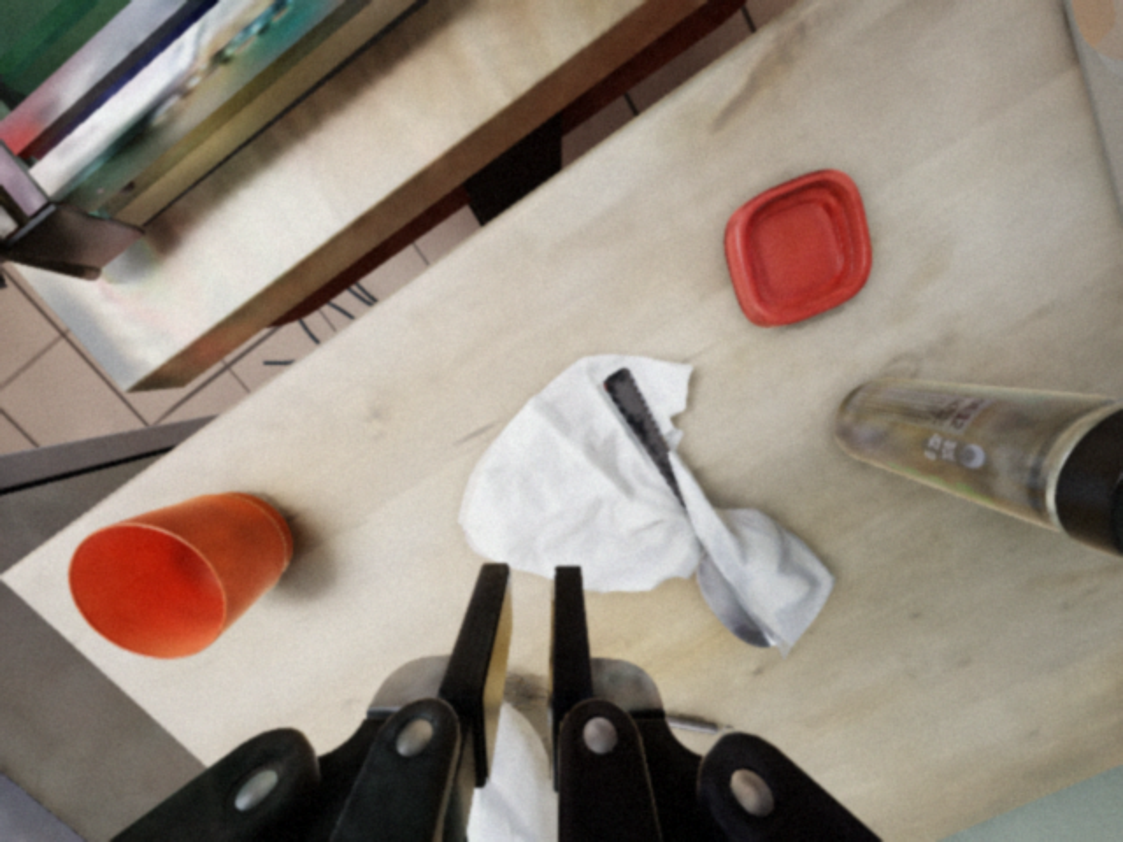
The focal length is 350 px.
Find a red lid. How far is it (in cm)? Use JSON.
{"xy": [788, 237], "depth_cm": 17.5}
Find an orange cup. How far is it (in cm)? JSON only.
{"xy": [165, 609], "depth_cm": 19.0}
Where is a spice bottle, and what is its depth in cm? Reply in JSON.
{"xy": [990, 435], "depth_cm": 12.5}
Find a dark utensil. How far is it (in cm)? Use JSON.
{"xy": [653, 442], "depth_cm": 19.2}
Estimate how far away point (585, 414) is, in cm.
19.3
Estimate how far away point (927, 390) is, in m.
0.156
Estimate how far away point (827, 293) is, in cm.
17.9
